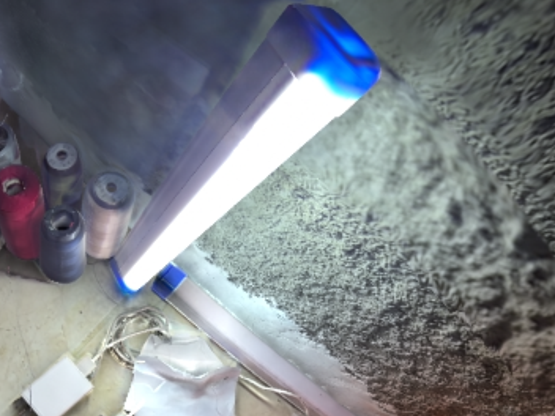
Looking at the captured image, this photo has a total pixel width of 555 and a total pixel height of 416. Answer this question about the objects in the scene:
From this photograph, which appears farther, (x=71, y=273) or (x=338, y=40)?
(x=71, y=273)

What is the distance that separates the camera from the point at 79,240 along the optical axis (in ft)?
0.852

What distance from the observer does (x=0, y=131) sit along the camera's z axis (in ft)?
0.837

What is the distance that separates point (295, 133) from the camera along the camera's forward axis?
149 millimetres

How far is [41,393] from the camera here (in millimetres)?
249

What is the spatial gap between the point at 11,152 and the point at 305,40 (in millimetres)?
261

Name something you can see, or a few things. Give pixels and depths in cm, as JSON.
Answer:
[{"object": "red thread cone", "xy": [7, 188], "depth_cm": 23.6}, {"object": "lit tube lamp", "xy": [240, 150], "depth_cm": 17.0}, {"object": "white cloth", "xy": [189, 367], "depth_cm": 33.4}, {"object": "unlit tube lamp", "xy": [336, 415], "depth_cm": 36.0}]

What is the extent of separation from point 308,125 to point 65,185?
230 millimetres

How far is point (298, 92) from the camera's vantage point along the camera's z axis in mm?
138

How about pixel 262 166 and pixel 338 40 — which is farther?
pixel 262 166

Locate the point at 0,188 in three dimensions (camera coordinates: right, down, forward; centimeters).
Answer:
(-20.8, -1.7, 22.7)

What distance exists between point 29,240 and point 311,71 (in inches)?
11.05

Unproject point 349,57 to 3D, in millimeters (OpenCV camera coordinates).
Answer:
(27, -54, 127)

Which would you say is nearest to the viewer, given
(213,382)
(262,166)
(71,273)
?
(262,166)

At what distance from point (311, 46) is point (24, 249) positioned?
304 millimetres

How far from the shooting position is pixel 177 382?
329 mm

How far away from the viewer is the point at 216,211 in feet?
0.665

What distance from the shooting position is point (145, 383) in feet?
1.029
